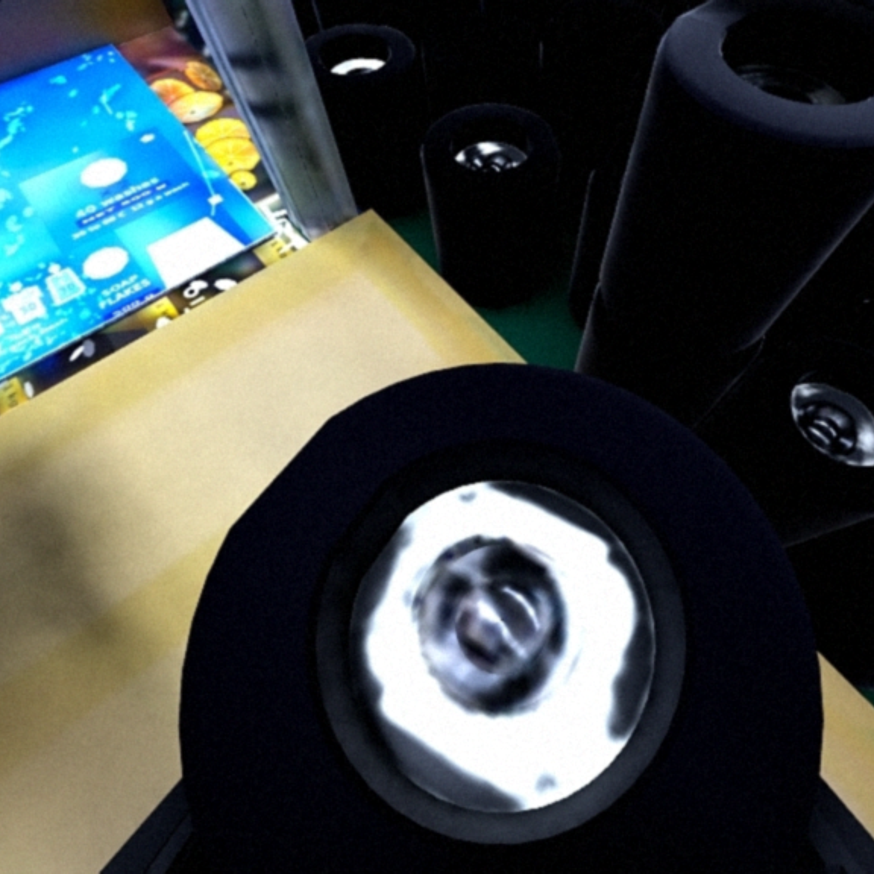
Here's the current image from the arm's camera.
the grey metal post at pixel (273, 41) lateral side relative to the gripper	Left
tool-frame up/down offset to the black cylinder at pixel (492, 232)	Up by 15.6 cm
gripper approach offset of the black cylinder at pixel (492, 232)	23.7 cm
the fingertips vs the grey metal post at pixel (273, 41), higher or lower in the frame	Lower
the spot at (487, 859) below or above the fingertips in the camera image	Below
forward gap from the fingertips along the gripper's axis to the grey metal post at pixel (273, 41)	20.9 cm
